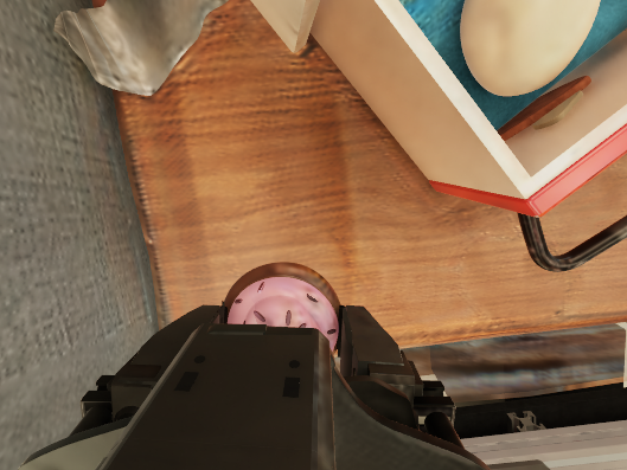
Find the distance between the spot at (488, 2) and the camera. I need it in cm. -> The range from the camera to the spot at (488, 2) is 11.2 cm.
Compared with the spot at (446, 456), is the spot at (542, 178) farther from the camera? -> Yep.
Which is farther from the spot the photo was taken from, the spot at (378, 449) or the spot at (615, 294)? -> In this photo, of the spot at (378, 449) and the spot at (615, 294), the more distant one is the spot at (615, 294).
Find the distance between the spot at (354, 271) and the camera. I need it in cm. -> Seen from the camera, the spot at (354, 271) lies at a depth of 21.1 cm.
